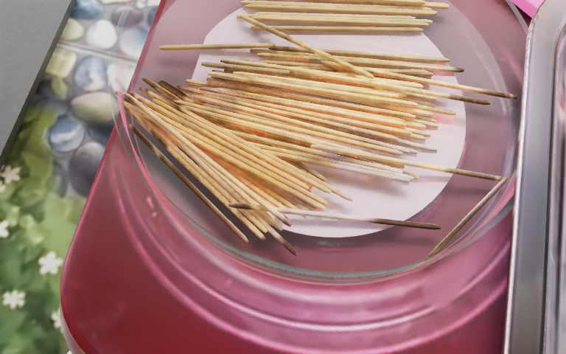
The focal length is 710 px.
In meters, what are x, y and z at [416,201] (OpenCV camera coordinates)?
(0.045, 0.008, 0.238)

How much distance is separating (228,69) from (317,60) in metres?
0.033

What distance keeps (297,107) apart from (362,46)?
3.9 cm

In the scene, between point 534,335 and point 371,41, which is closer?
point 534,335

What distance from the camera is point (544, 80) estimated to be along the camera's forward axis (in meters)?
0.240

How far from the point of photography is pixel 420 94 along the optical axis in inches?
9.97

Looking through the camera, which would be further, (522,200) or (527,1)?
(527,1)

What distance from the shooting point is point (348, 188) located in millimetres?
238

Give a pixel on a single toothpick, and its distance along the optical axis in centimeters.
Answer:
(412, 90), 24.9 centimeters

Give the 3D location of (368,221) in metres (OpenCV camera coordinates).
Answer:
(0.028, 0.014, 0.231)

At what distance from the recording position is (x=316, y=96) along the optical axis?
0.251 meters

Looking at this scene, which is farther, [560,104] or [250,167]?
[560,104]

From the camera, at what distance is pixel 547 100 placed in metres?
0.236

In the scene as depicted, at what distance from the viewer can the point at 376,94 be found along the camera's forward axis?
9.79 inches

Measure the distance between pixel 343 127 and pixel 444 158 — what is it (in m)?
0.037

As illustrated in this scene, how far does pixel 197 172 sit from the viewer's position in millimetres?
233

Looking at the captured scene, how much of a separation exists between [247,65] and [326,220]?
2.43 inches

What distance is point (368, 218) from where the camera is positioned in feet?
0.757
